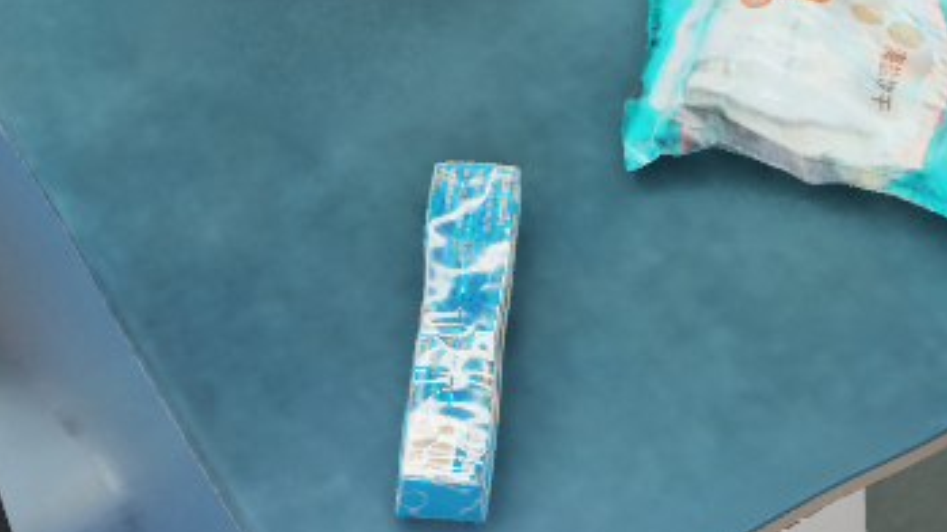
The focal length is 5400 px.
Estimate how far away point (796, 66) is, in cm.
310.7
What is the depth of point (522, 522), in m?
3.02
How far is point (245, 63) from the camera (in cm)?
319.1
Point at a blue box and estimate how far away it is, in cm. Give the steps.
Position in the image: (473, 191)
Endpoints: (440, 517), (477, 162)
Size in the image = √((477 - 440)² + (517 - 162)²) = 357 px
Actual size ≈ 20.9 cm
Distance = focal length · actual size / size in the image = 5400 · 20.9 / 357 = 316.1 cm
